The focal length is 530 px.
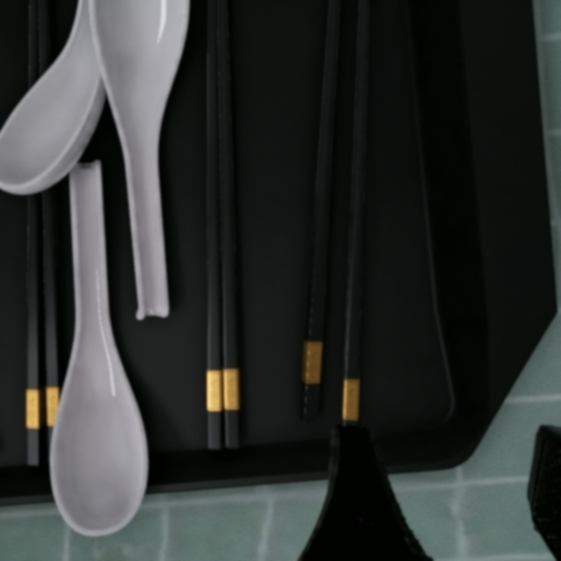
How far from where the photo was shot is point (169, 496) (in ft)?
0.818

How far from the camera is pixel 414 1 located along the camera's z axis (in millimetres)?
219

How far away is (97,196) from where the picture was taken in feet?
0.744

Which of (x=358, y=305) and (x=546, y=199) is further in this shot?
(x=358, y=305)

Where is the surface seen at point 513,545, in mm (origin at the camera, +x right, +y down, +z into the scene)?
(105, 120, 240)

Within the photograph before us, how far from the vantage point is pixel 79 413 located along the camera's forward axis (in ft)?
0.778

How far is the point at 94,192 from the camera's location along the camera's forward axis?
22.9cm

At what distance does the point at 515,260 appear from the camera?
0.663 feet

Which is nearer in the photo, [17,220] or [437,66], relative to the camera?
[437,66]

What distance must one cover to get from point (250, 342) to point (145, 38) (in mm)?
139

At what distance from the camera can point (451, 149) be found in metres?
0.211

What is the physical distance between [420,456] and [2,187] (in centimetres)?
20.2

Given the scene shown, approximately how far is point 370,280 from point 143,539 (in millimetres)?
162

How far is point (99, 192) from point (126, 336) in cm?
6.6

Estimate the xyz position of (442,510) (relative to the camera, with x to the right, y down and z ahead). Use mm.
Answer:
(73, 104, 241)

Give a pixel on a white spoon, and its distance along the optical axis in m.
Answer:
[154,35], 0.225 m

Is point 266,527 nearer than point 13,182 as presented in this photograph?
No

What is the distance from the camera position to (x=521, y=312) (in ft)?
0.667
